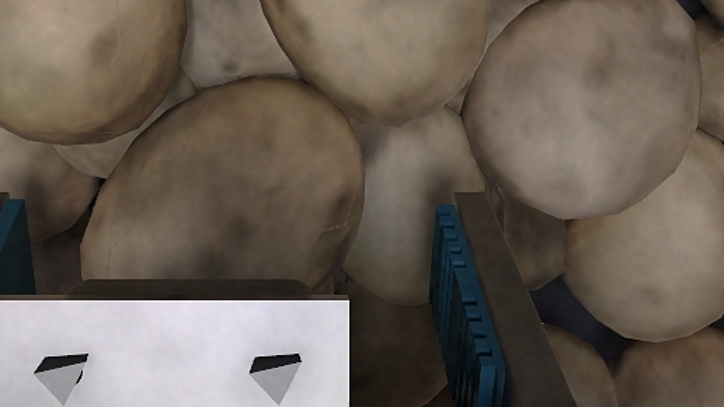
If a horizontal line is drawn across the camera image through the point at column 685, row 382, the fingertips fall above it.
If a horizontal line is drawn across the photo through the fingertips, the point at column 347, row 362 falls below it.
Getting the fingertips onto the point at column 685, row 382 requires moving 10.7 cm to the right, 6.2 cm down and 3.6 cm forward.
